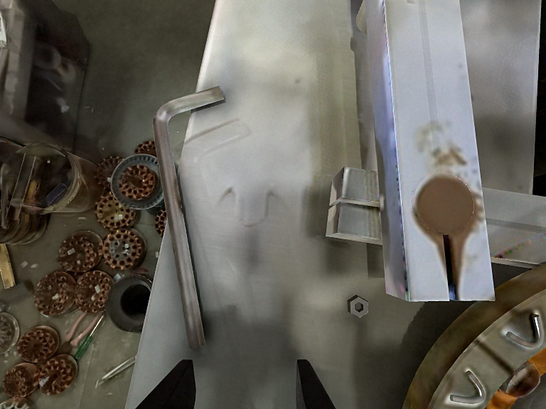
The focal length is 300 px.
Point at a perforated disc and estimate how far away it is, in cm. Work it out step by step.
Location: (89, 245)
Opposite edges: (59, 251), (103, 251)
Size in pixels = 103 - 59 = 44 px
Physical size ~ 12.9 cm
Distance from the camera = focal length * physical size / size in pixels = 300 * 12.9 / 44 = 88.0 cm
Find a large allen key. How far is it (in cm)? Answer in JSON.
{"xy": [190, 103], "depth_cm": 15.2}
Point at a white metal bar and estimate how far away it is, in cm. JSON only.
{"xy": [457, 222], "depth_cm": 9.9}
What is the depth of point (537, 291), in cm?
10.3
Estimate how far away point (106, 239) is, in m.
0.927
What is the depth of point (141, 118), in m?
1.009
